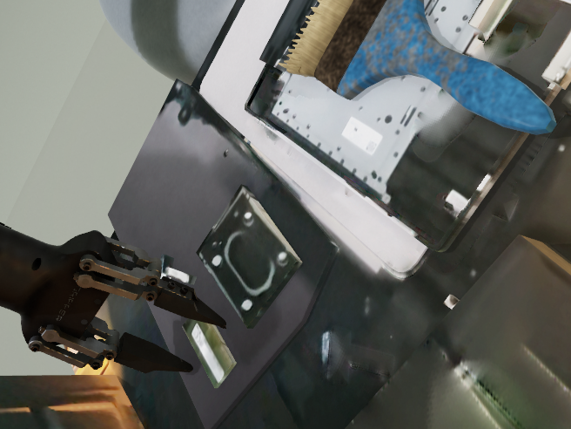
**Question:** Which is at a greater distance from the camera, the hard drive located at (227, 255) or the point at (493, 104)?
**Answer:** the hard drive located at (227, 255)

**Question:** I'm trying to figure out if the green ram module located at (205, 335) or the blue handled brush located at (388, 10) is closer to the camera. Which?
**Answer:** the blue handled brush

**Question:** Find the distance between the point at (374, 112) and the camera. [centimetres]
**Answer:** 42.5 cm

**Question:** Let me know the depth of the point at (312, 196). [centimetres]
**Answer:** 45.9 cm

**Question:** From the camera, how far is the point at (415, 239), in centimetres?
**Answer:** 38.8 cm

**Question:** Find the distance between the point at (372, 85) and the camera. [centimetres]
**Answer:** 43.1 cm

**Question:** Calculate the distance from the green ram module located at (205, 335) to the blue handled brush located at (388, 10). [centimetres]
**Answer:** 28.0 cm

